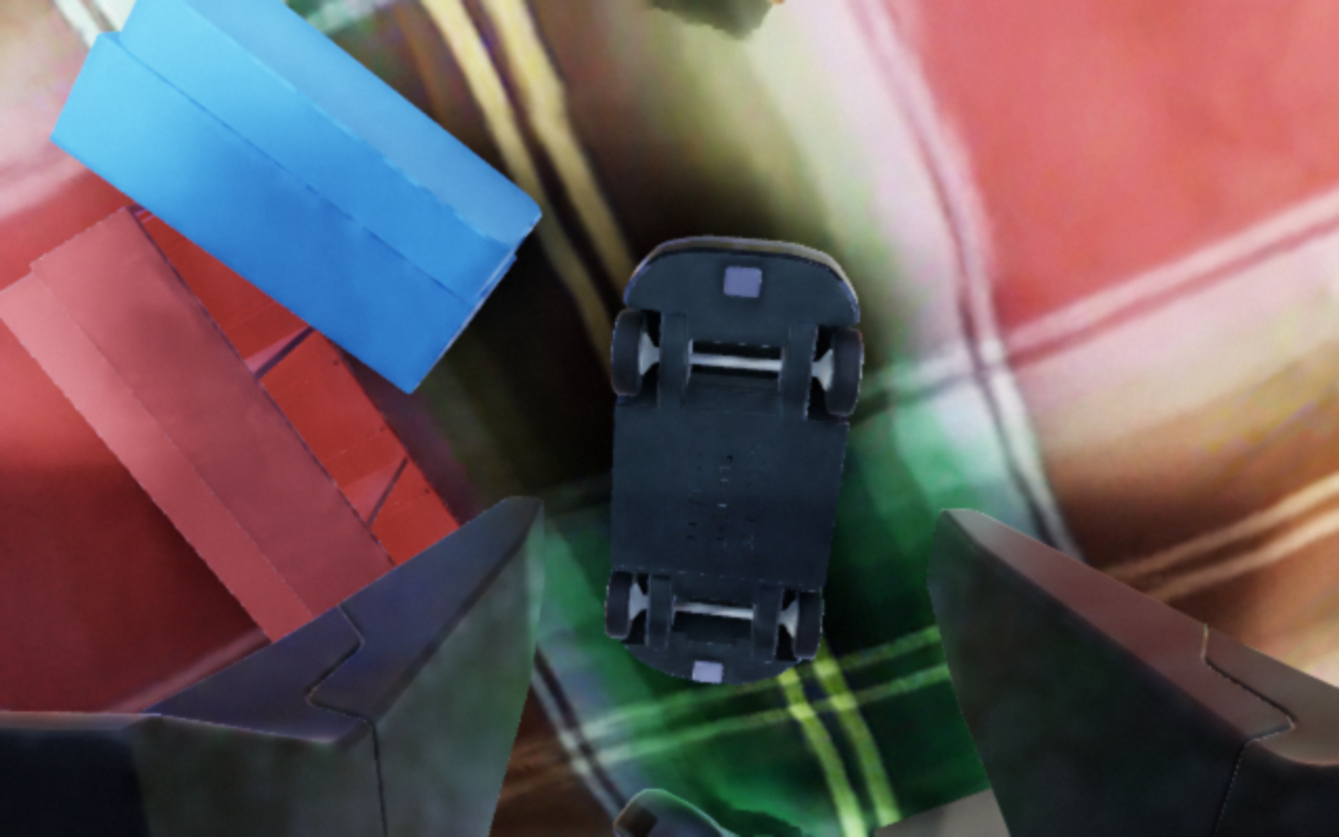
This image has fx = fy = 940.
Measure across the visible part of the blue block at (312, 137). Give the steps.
True size ≈ 2.8 cm
Edge pixels: (224, 263), (363, 66)
Size in the image = √((363 − 224)² + (263 − 66)²) = 241 px
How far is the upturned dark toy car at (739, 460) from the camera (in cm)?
11.0
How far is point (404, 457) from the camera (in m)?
0.13
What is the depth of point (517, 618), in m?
0.09
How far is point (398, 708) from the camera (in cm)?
6.4
